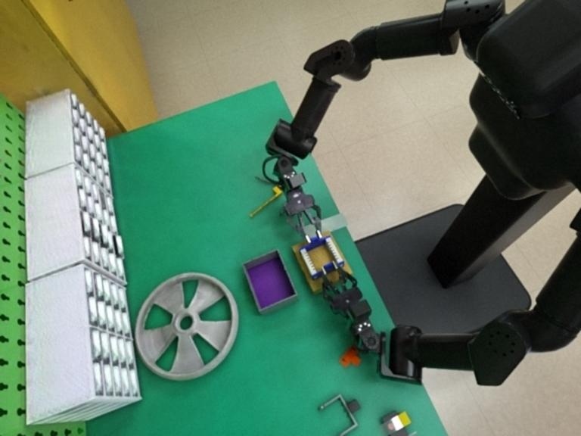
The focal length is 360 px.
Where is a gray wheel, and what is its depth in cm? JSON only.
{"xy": [151, 346], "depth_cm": 102.2}
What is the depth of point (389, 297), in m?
1.62
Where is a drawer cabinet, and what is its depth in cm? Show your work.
Pixel: (65, 123)
Edge pixels: (25, 143), (105, 144)
Apparent size = sqrt((105 - 25)^2 + (144 - 143)^2) = 80 px
True size ≈ 26.0 cm
Distance from the camera = focal length * true size / apparent size = 360 * 26.0 / 80 = 117.0 cm
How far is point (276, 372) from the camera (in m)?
0.97
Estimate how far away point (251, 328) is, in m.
1.03
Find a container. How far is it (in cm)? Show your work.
Pixel: (270, 296)
Edge pixels: (258, 256), (280, 308)
Apparent size = sqrt((280 - 258)^2 + (308 - 256)^2) = 56 px
True size ≈ 16.1 cm
Distance from the camera = focal length * true size / apparent size = 360 * 16.1 / 56 = 103.5 cm
